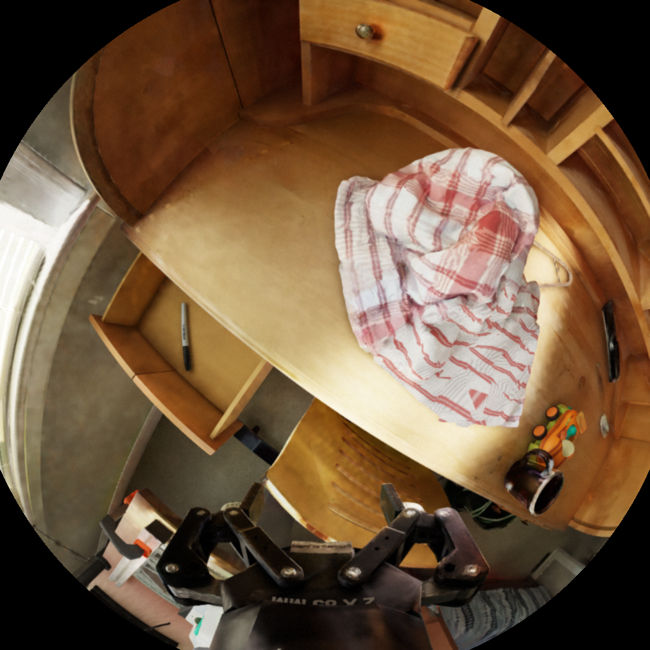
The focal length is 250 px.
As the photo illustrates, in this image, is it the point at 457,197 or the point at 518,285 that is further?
the point at 518,285

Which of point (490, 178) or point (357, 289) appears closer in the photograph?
point (490, 178)

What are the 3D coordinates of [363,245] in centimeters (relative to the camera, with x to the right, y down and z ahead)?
(4.3, -9.0, 26.4)

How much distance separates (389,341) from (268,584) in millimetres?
247

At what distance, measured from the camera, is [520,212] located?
6.01 inches

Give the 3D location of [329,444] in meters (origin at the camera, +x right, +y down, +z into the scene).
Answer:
(0.008, 0.194, 0.368)

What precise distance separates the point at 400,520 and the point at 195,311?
0.476 metres

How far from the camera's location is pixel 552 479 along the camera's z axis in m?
0.205

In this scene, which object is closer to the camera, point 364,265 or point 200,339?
point 364,265

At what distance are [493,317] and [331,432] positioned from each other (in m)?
0.315

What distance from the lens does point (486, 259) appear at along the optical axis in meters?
0.161

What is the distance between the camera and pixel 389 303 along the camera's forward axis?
10.41 inches

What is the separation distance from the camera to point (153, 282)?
1.380ft

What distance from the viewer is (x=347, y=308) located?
274mm

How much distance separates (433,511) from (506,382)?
29.8cm

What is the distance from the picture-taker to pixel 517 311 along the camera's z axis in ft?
0.835

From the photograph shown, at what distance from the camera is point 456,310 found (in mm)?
217
